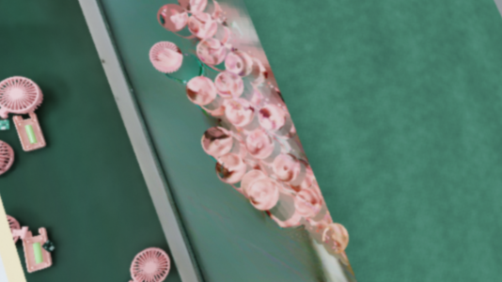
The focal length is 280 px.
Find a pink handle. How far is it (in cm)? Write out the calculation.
Pixel: (27, 128)
Edges: (25, 119), (35, 149)
Size in the image = sqrt((35 - 25)^2 + (149 - 119)^2) = 32 px
True size ≈ 8.3 cm
Depth = focal length * true size / size in the image = 280 * 8.3 / 32 = 72.6 cm
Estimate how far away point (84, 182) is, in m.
0.744
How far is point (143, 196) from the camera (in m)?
0.777
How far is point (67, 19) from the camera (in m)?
0.805
